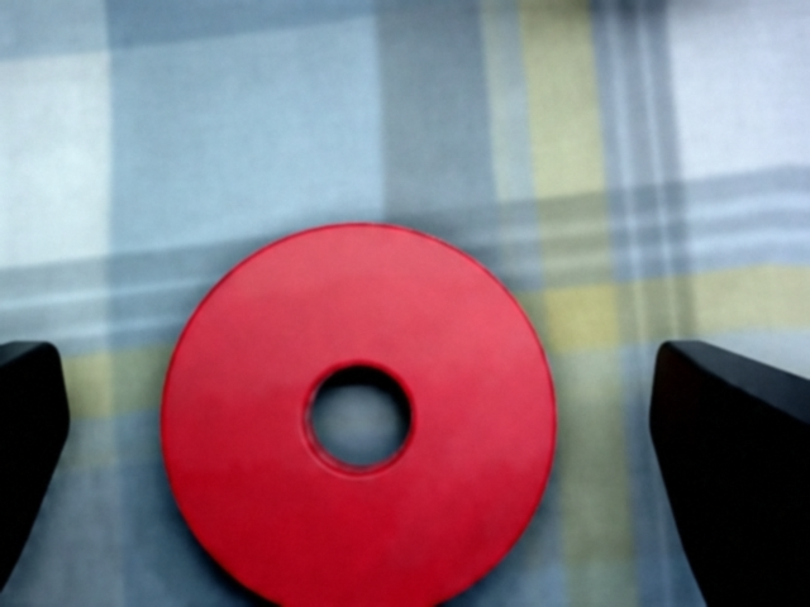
With the gripper as reference, the spot at x=611, y=100 sits to the right.
The fingertips would draw level with the spot at x=51, y=157 after a forward move of 0.9 in.
Taken left-right from the claw, the red disc is located 0.3 in right.
Along where the gripper points, the separation between its tips and the red disc is 0.3 in.
The side of the gripper that the spot at x=51, y=157 is on is the left.
The up/down offset of the spot at x=424, y=33 from the tool axis, in the gripper's frame, is 1.3 in up.
